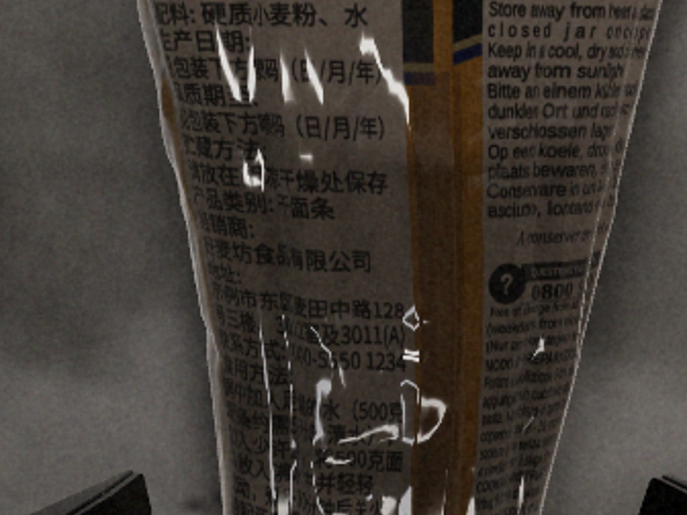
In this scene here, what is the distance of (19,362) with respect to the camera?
16.2 centimetres

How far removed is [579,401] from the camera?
0.538 feet

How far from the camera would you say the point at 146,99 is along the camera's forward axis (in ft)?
0.482

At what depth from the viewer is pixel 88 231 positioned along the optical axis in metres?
0.154

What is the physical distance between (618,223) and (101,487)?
0.320 ft

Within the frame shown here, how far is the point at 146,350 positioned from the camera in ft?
0.528

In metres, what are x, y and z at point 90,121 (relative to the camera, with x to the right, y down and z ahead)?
(-0.044, -0.024, 0.148)

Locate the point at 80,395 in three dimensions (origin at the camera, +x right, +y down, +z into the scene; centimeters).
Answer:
(-5.0, 2.6, 16.4)

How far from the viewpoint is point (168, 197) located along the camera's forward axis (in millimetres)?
152

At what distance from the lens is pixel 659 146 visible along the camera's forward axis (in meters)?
0.149

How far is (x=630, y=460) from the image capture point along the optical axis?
0.550 feet

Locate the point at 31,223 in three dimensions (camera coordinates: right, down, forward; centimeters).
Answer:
(-5.6, -0.6, 15.4)

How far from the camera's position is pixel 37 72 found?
146 mm
